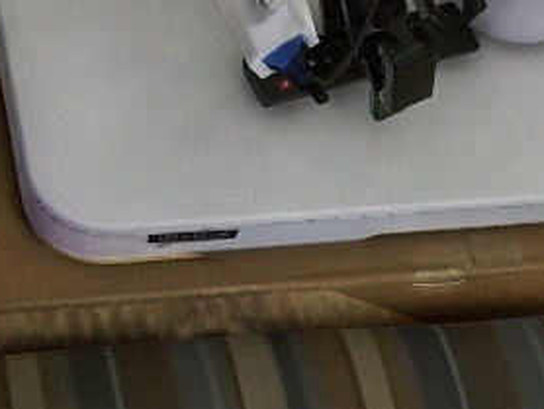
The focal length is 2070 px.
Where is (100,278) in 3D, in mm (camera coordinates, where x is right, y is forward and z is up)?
(-101, 1220, -44)

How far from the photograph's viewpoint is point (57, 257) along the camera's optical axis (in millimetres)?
1223

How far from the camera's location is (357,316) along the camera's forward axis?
128.8cm

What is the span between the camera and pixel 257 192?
1.228 m

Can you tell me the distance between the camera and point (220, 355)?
1.223 metres

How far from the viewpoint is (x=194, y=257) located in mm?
1241

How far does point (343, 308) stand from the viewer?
50.25 inches

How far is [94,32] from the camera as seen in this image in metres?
1.271

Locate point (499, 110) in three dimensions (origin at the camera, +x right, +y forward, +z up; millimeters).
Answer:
(142, 1300, 58)

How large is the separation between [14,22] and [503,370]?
36.5 cm

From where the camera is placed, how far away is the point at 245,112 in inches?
49.60

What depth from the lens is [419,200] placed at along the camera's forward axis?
1.249 m

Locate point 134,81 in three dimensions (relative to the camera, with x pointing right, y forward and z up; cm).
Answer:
(-8.4, 125.6, 7.5)
